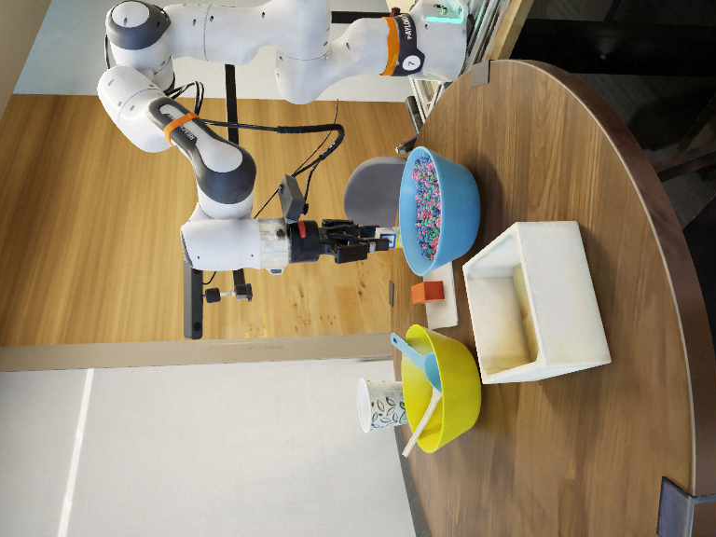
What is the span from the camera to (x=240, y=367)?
95.62 inches

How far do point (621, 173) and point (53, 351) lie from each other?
95.59 inches

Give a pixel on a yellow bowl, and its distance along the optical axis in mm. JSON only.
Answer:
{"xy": [453, 405], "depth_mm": 723}

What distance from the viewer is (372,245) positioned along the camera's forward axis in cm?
97.2

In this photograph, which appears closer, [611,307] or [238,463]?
[611,307]

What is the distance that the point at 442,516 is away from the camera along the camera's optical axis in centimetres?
92.7

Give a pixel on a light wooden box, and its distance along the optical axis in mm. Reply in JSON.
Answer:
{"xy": [534, 300], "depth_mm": 510}

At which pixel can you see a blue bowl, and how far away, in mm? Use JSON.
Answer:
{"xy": [453, 202], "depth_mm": 705}

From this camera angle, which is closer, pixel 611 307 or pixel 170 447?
pixel 611 307

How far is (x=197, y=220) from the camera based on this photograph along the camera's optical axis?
0.95 m

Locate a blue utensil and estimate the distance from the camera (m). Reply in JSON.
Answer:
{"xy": [425, 364], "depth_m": 0.818}

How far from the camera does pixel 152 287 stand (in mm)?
2632

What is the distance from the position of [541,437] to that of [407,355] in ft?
0.86

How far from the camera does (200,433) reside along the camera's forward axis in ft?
7.26

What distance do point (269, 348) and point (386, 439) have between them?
0.64m

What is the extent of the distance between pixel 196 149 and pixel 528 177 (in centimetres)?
52.9

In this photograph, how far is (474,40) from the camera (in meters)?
1.18

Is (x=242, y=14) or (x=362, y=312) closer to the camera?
(x=242, y=14)

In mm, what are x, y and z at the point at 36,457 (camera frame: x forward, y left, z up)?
(2046, 1215, -715)

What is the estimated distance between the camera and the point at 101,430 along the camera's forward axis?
7.061 feet

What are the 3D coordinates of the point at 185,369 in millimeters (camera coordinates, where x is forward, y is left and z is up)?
(2379, 745, -436)
